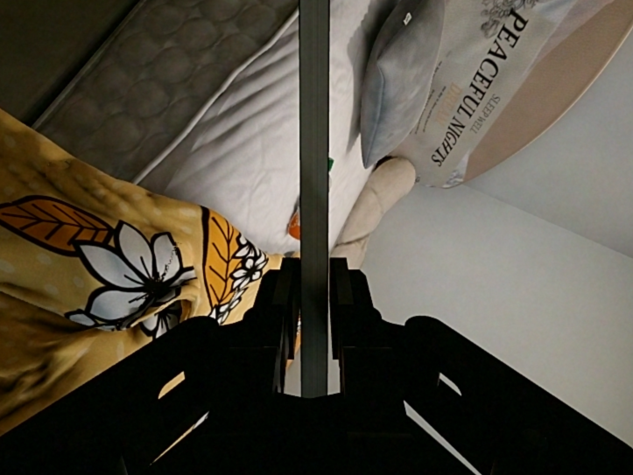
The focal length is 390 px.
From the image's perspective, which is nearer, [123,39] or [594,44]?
[123,39]

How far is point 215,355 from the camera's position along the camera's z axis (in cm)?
11.0

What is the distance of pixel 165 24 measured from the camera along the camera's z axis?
663 mm

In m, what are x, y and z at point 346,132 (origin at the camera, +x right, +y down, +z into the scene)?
(0.077, -0.271, 1.008)

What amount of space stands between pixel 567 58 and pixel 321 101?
148.9 centimetres

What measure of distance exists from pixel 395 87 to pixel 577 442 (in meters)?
0.844

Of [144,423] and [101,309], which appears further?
[101,309]

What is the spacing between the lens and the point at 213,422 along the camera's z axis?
7.6cm

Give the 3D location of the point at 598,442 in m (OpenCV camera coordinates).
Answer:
(0.055, 0.040, 0.075)

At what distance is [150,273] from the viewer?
0.451m

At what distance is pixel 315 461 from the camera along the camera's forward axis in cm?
7.5

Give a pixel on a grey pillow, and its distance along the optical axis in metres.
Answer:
[405,78], 0.825 metres

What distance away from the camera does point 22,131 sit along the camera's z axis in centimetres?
48.6

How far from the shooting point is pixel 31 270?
1.402 feet

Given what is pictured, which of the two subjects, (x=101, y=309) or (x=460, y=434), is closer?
(x=460, y=434)

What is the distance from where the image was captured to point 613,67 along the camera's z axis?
128.6 centimetres

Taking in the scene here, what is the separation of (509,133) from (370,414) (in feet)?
6.032

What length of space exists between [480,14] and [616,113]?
0.679 metres
